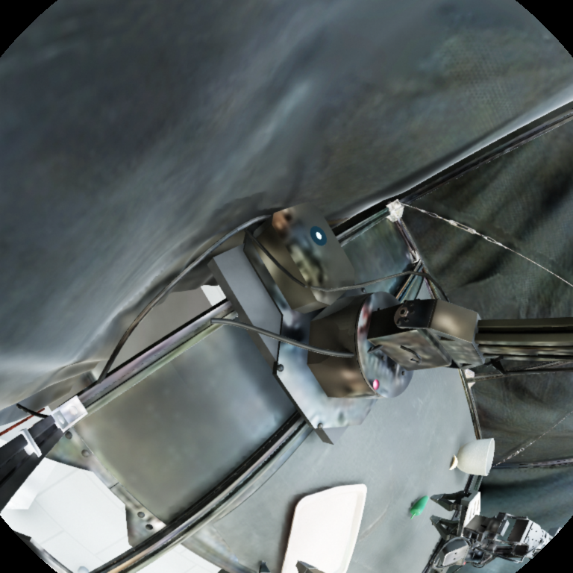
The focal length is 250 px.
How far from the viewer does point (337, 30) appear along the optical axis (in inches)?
4.35

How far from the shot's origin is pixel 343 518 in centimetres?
27.8

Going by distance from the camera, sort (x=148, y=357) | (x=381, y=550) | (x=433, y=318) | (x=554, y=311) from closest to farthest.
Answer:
(x=433, y=318) → (x=148, y=357) → (x=381, y=550) → (x=554, y=311)

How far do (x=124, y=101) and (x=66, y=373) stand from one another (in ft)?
1.468

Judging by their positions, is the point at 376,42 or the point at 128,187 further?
the point at 376,42

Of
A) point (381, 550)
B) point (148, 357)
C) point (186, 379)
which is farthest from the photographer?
point (381, 550)

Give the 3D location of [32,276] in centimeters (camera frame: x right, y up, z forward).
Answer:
(-10.5, 0.4, 6.7)

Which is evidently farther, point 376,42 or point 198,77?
point 376,42

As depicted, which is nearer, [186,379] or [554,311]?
[186,379]

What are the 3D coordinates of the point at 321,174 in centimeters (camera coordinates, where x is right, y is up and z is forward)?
(4.9, 15.8, 33.2)

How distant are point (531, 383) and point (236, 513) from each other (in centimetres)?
89.8

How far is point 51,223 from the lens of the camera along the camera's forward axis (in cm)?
6.3

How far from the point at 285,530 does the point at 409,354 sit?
292 millimetres

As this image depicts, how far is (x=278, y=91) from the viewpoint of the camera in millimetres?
153

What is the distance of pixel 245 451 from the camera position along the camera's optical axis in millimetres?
247

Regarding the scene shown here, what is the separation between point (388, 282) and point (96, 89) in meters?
0.539

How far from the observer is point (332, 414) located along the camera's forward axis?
0.922 feet

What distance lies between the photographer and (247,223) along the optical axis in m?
0.251

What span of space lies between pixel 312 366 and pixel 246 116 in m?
0.254

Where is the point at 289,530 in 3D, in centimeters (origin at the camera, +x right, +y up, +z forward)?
(0.5, -33.6, 23.2)

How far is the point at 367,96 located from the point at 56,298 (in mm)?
318

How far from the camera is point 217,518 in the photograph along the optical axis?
7.75 inches

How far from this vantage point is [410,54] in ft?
0.497
